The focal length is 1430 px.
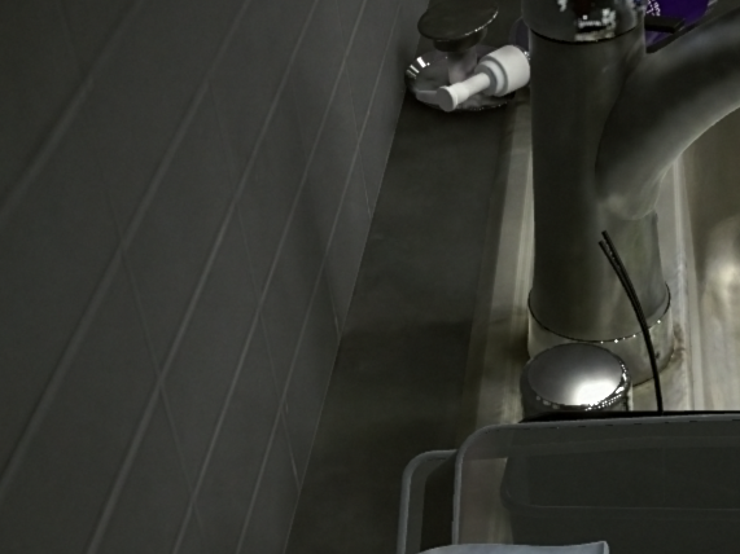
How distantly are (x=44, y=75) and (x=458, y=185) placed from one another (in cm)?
43.0

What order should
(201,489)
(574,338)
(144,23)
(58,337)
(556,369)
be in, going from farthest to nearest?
(574,338) > (556,369) > (201,489) > (144,23) > (58,337)

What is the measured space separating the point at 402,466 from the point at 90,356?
0.790 feet

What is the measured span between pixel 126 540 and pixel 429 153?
43.0 cm

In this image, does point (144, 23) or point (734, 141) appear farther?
point (734, 141)

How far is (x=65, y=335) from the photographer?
0.356 m

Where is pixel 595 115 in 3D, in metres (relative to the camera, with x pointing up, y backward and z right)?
(0.061, -0.539, 0.086)

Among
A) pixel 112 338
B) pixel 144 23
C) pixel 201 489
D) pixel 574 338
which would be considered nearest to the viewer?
pixel 112 338

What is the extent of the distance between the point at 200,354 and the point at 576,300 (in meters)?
0.190

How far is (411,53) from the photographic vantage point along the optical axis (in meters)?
0.874

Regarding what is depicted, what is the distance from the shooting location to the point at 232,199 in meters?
0.497

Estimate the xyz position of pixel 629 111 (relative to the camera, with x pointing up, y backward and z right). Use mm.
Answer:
(62, -533, 98)

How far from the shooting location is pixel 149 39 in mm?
418

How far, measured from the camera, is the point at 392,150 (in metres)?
0.796

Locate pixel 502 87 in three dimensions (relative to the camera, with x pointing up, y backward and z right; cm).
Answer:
(10.3, -77.3, 7.2)

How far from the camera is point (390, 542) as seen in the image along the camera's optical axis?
55.5cm

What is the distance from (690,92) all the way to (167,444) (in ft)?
0.746

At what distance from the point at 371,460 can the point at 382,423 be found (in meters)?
0.022

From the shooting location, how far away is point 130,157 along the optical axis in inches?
15.79

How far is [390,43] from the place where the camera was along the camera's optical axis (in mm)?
804

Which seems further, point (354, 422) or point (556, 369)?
point (354, 422)

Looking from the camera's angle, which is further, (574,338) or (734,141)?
(734,141)

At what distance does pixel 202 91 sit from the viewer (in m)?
0.466
